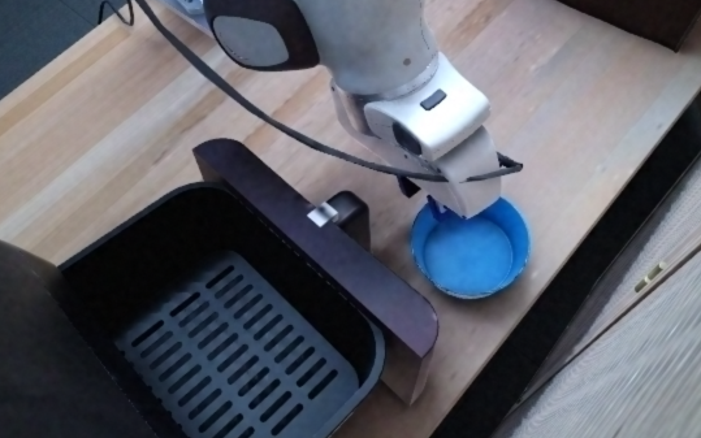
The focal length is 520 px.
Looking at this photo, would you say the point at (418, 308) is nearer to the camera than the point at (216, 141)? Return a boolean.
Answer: true
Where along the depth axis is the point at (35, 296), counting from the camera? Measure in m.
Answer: 0.358 m
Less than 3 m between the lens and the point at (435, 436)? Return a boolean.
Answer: true
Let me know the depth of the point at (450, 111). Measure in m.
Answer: 0.384 m
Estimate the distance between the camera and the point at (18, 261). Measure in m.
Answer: 0.383 m
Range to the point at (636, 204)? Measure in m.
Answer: 1.371 m
